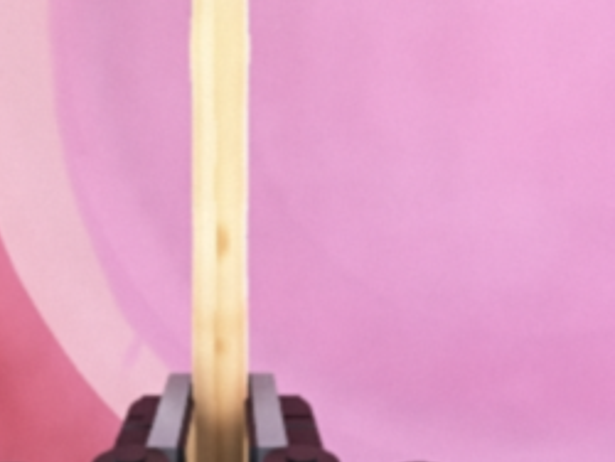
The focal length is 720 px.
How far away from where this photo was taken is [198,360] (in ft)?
0.440

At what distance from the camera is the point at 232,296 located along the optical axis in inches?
5.18

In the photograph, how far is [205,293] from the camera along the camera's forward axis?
13.1 centimetres

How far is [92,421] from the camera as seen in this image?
8.83 inches

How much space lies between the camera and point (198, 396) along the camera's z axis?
0.444 feet

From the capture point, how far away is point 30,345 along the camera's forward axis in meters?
0.212

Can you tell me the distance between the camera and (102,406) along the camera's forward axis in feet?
0.756
